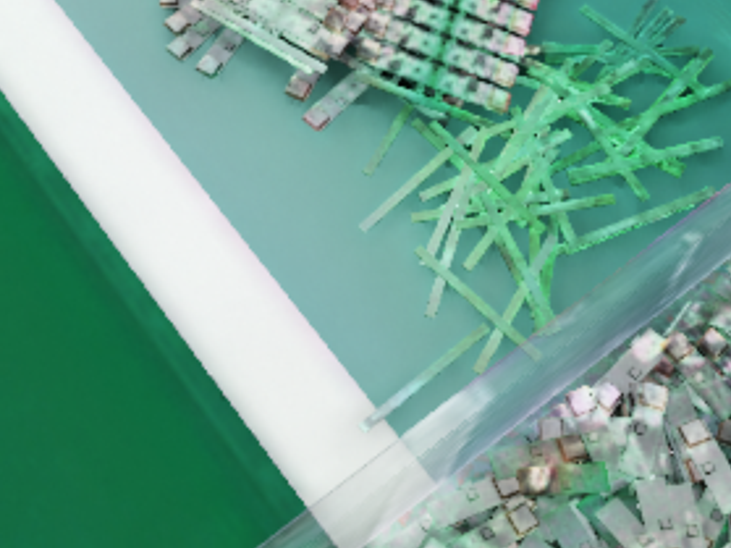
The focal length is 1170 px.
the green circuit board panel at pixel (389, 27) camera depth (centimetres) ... 47
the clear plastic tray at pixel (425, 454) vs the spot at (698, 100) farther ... spot at (698, 100)
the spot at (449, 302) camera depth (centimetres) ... 45
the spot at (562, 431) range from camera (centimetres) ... 42
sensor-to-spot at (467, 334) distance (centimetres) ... 45
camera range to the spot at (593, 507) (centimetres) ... 41
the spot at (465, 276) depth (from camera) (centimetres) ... 46
